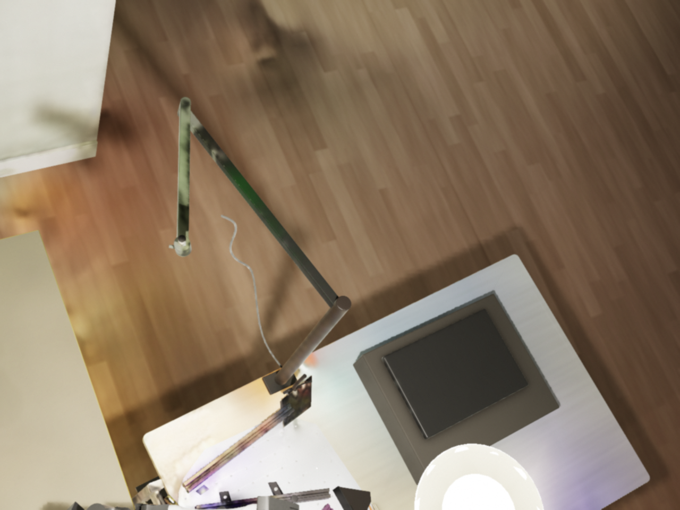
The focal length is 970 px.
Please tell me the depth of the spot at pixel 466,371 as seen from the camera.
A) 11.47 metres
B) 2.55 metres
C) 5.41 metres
B) 2.55 metres
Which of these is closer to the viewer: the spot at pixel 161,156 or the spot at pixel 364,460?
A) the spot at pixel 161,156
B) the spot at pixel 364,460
B) the spot at pixel 364,460
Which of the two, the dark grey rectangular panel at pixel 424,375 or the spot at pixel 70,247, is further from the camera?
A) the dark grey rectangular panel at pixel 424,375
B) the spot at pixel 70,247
B) the spot at pixel 70,247
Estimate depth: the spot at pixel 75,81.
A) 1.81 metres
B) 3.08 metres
B) 3.08 metres
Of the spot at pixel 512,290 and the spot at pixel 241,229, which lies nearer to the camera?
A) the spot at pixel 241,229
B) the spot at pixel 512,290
B) the spot at pixel 512,290
